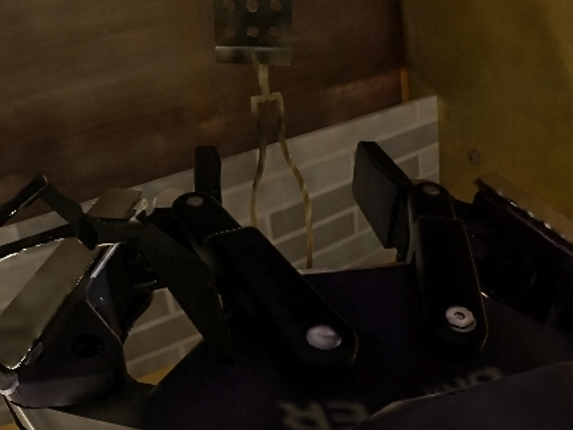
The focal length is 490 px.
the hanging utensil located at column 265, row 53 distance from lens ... 6.6 inches.
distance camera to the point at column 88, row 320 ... 3.2 inches.
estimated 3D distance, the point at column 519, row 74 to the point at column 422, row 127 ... 2.7 inches.
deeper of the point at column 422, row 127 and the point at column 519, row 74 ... The point at column 422, row 127.
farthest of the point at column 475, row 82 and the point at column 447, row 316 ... The point at column 475, row 82.
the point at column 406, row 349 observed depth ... 3.3 inches.
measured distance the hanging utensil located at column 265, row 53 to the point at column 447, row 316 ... 4.7 inches.
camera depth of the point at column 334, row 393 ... 3.0 inches.
